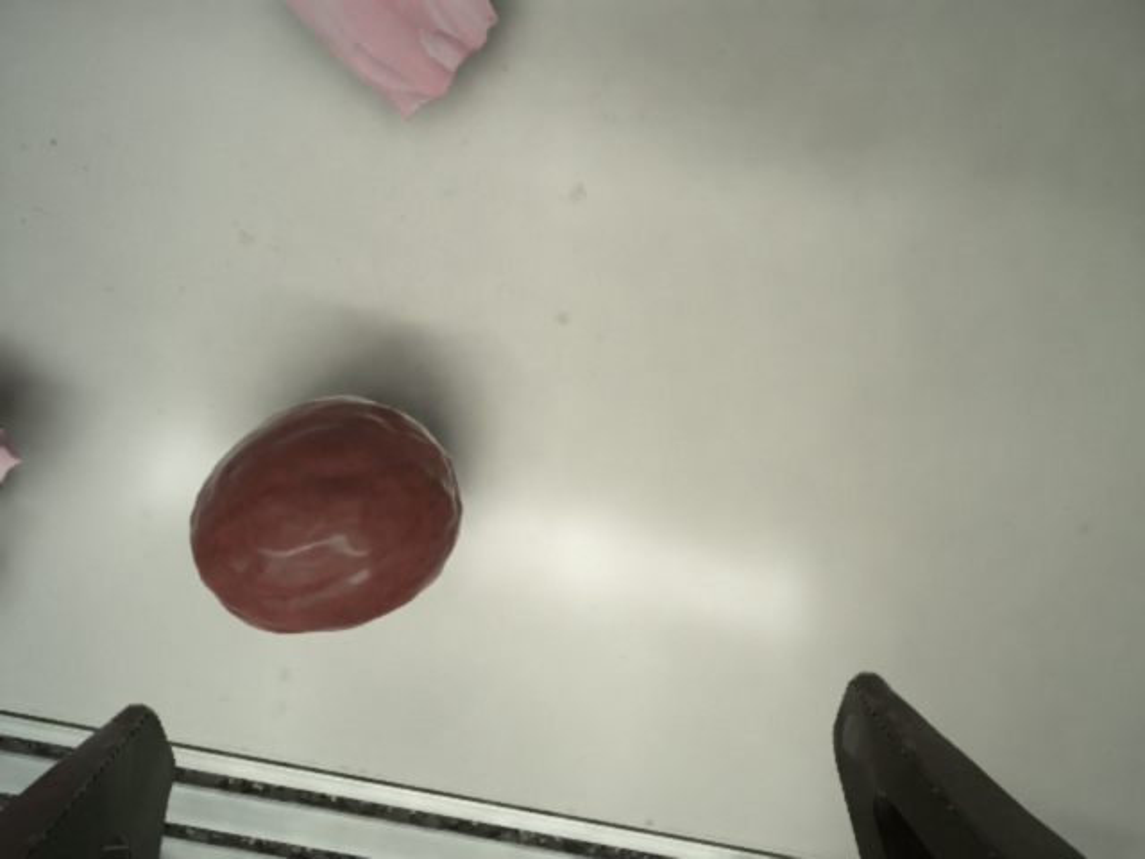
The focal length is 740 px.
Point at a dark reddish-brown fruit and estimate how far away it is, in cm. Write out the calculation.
Pixel: (292, 496)
Edge pixels: (223, 605), (429, 433)
Span in pixels = √((429 − 223)² + (605 − 433)²) = 268 px
Actual span ≈ 7.7 cm
Depth = focal length × actual span ÷ span in pixels = 740 × 7.7 ÷ 268 = 21.3 cm
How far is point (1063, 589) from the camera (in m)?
0.288
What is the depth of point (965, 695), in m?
0.301
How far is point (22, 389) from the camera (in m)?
0.269
